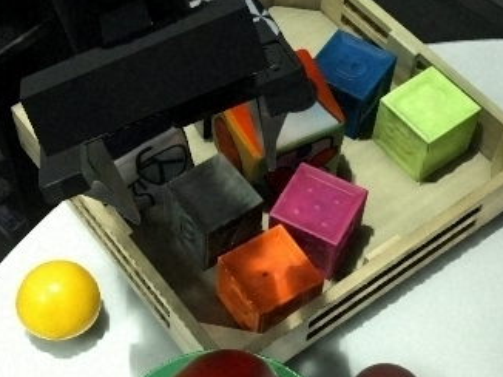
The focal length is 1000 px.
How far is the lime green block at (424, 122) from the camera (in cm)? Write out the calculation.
Physical size ~ 7.3 cm
Endpoints: (391, 157), (457, 88)
Apparent size = sqrt((457 - 391)**2 + (157 - 88)**2) = 95 px
Depth = focal length * physical size / apparent size = 1000 * 7.3 / 95 = 76.8 cm
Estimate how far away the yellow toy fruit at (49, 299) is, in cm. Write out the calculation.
Physical size ~ 6.1 cm
Endpoints: (15, 299), (100, 299)
Apparent size = 100 - 15 = 85 px
Depth = focal length * physical size / apparent size = 1000 * 6.1 / 85 = 71.8 cm
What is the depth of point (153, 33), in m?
0.375
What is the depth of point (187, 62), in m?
0.366
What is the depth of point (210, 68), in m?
0.368
